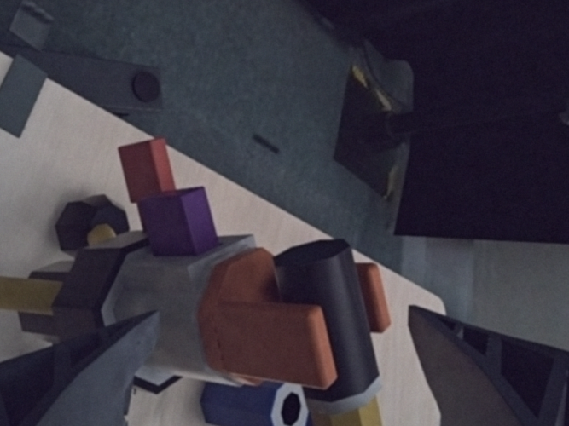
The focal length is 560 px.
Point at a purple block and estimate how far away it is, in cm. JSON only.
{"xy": [182, 227], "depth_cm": 18.7}
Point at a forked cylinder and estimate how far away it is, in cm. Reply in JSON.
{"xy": [319, 317], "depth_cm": 14.6}
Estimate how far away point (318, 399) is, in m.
0.158
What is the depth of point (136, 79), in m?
1.006
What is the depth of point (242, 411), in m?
0.330
